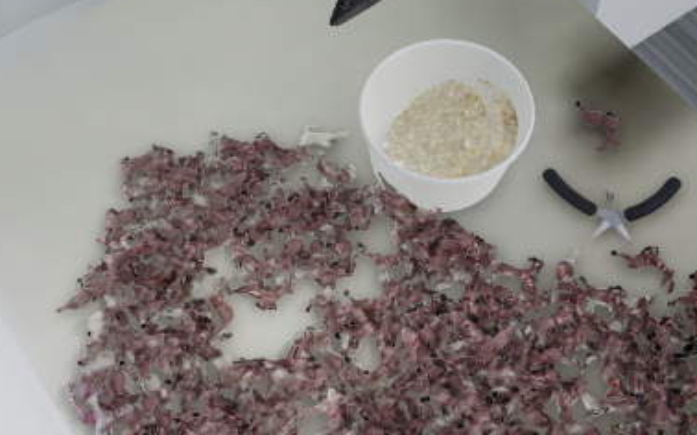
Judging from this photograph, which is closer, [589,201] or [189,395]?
[189,395]

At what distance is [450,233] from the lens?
94.0 centimetres

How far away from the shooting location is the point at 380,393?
864mm

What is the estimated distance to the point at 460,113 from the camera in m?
0.963

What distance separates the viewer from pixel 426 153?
3.122ft

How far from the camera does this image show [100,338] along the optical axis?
0.899m

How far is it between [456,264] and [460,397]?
11.3cm

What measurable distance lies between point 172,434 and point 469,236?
0.288 m

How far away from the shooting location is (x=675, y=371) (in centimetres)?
87.2

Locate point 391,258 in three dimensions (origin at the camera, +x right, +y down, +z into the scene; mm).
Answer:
(36, 34, 924)

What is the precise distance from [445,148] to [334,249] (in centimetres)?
12.8

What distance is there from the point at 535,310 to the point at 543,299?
0.011 m

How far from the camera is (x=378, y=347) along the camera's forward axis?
2.910 feet

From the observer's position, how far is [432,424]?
848 millimetres

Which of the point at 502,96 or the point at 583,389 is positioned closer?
the point at 583,389

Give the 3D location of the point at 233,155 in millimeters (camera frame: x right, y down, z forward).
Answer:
(-102, -54, 981)

